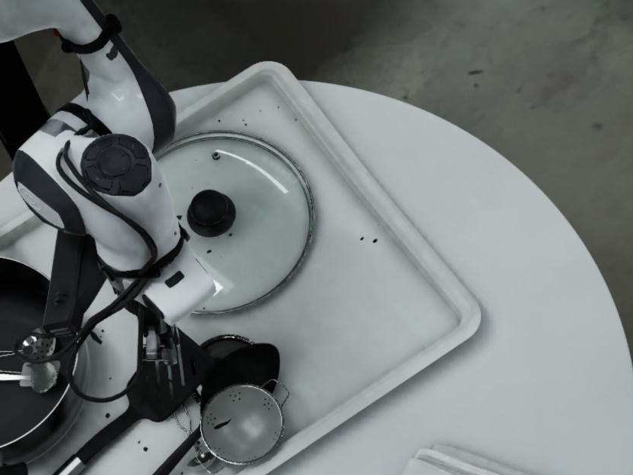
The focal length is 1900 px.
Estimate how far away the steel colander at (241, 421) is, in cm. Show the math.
Actual span ≈ 9.7 cm
Edges: (231, 385), (253, 462)
Span in pixels = √((253 − 231)² + (462 − 385)²) = 80 px
Distance = focal length × actual span ÷ span in pixels = 1900 × 9.7 ÷ 80 = 230.4 cm
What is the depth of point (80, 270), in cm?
199.2
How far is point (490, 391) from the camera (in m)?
2.228
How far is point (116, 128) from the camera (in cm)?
192.1
